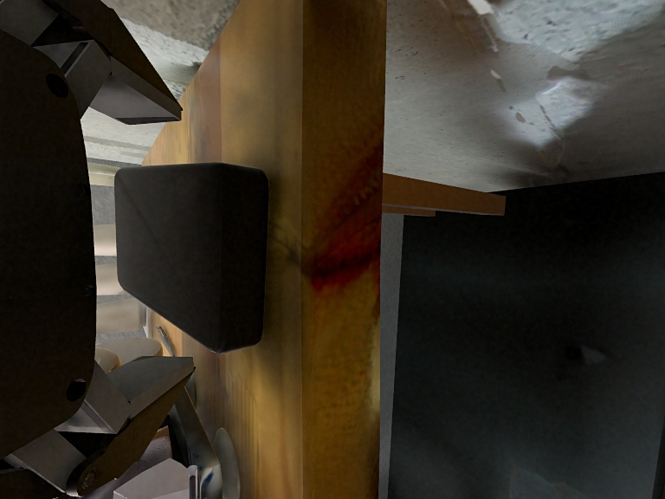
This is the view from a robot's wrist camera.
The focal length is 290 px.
| 3D dist the black block near x=184, y=249 to the point at x=621, y=443 | 94 centimeters |
| distance camera to the black block near x=184, y=249 | 13 centimeters |
| real distance the point at x=371, y=288 to the point at x=214, y=294 | 7 centimeters |
| the point at x=546, y=197 z-depth | 71 centimeters |
| farther of the point at x=621, y=443 and the point at x=214, y=294 | the point at x=621, y=443 |
| depth difference (the point at x=144, y=301 farther than the point at x=342, y=444) | 5 centimeters |
| sensor-to-point at x=371, y=288 distance | 13 centimeters |
| the point at x=331, y=277 distance from viewpoint | 11 centimeters |
